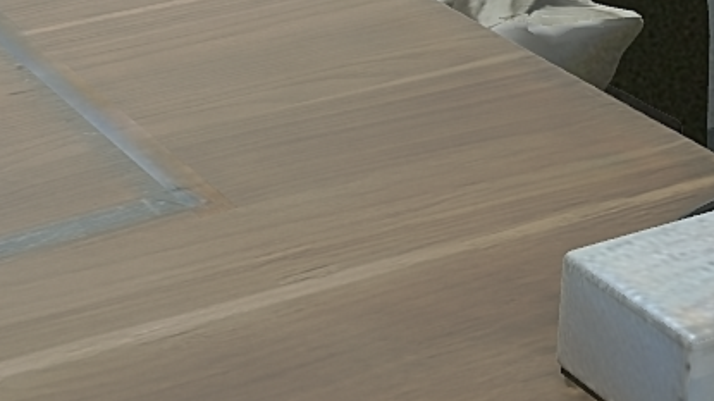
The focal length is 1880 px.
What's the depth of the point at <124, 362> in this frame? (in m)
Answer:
It's roughly 0.671 metres from the lens.
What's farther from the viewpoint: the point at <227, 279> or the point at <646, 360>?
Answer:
The farther one is the point at <227, 279>.
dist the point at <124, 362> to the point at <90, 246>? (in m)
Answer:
0.098 metres or so.
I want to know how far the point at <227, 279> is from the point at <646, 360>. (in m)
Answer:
About 0.189 metres apart.
